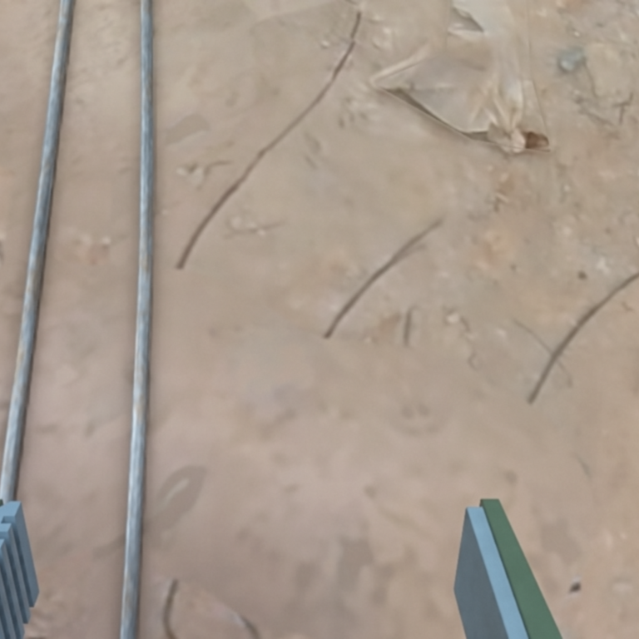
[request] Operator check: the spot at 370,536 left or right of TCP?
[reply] Right
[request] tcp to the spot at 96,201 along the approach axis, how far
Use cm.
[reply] 34.1 cm
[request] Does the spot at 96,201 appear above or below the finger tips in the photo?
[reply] Above
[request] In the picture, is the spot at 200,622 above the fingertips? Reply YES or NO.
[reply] NO
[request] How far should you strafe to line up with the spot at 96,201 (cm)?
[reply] 10.7 cm to the left
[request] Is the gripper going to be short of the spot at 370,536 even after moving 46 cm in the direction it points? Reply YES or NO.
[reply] NO
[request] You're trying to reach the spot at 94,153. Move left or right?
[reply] Left
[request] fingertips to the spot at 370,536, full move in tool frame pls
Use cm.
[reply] 5.8 cm to the right, 18.8 cm down and 20.0 cm forward
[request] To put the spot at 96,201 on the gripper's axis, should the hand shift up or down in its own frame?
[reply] Down
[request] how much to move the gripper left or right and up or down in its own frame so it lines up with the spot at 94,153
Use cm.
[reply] 11.0 cm to the left and 2.1 cm down
